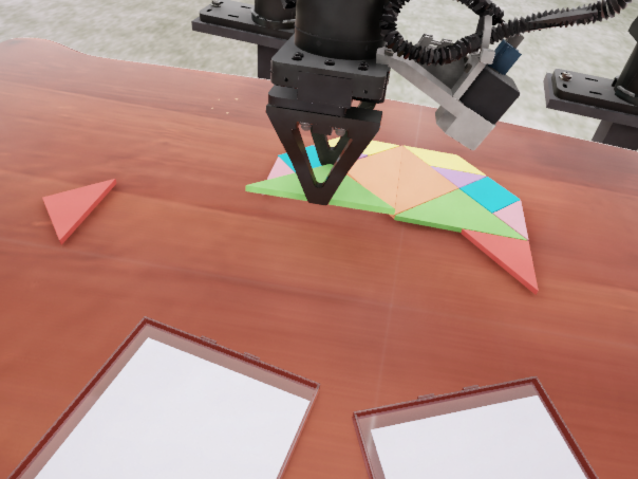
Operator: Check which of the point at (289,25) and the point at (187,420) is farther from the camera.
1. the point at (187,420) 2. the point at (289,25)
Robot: 2
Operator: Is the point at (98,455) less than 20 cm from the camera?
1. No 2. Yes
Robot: 1
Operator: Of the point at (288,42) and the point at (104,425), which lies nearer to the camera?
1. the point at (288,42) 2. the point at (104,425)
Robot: 2
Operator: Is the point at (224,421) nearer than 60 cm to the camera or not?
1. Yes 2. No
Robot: 1
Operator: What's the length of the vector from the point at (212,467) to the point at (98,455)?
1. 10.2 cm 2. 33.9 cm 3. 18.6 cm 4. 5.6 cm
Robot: 4
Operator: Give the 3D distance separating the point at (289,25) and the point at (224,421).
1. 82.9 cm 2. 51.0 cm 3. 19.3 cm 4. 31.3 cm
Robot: 2
